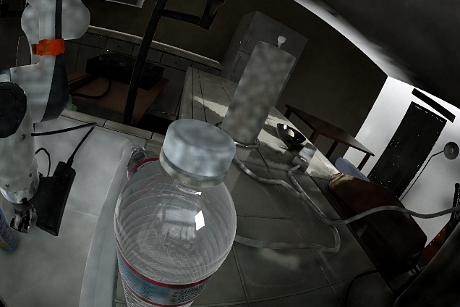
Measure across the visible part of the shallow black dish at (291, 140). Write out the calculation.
Actual span ≈ 11.9 cm
Opposite edges: (276, 128), (303, 141)
Apparent span = √((303 − 276)² + (141 − 128)²) = 30 px
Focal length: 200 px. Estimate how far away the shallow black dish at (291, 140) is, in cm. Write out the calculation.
Depth = focal length × actual span / apparent span = 200 × 11.9 / 30 = 79.3 cm
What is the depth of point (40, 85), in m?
0.173
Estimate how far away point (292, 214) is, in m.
0.394
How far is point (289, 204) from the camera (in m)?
0.422
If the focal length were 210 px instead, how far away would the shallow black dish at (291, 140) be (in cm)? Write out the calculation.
Depth = focal length × actual span / apparent span = 210 × 11.9 / 30 = 83.3 cm
